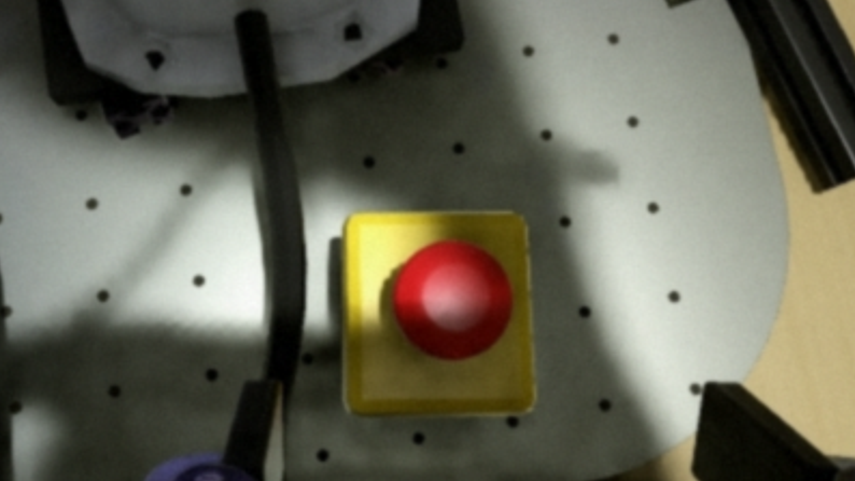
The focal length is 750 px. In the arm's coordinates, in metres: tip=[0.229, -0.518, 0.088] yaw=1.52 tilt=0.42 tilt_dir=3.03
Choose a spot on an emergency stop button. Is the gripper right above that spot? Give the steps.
Emergency stop button: pixel (449, 331)
Going straight down, the gripper lands at: (422, 401)
Error right in the image ≈ 0.004 m
Error up in the image ≈ 0.021 m
Image right, in the arm's axes = (cos(yaw), sin(yaw)) = (cos(1.52), sin(1.52)) = (0.051, 0.999)
Image up, in the arm's axes = (-sin(yaw), cos(yaw)) = (-0.999, 0.051)
Move = error right × image right + error up × image up = 0.004 × (0.051, 0.999) + 0.021 × (-0.999, 0.051) = (-0.021, 0.005) m
Goal = tip + move = (0.229, -0.518) + (-0.021, 0.005) = (0.208, -0.513) m
Length of the move = √((-0.021)² + 0.005²) = 0.022 m
Lined up (within 0.02 m)? 0.022 ≥ 0.02, so no
